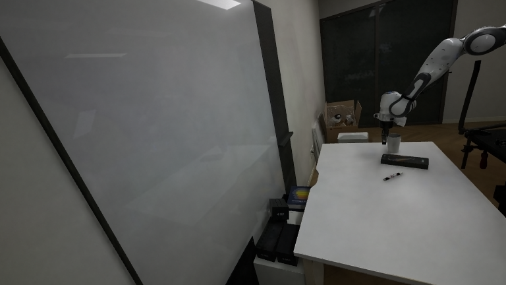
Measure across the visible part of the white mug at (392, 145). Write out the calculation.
Actual size ≈ 15.0 cm
Edges: (391, 152), (394, 133)
Size in pixels = sqrt((394 - 391)^2 + (152 - 133)^2) = 19 px
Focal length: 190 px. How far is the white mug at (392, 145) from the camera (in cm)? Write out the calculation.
Distance = focal length * actual size / size in pixels = 190 * 15.0 / 19 = 150.0 cm
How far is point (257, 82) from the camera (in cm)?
123.6
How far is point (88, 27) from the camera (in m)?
0.46
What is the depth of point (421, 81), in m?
1.00
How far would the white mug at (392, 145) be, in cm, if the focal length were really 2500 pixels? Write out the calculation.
Distance = focal length * actual size / size in pixels = 2500 * 15.0 / 19 = 1973.7 cm
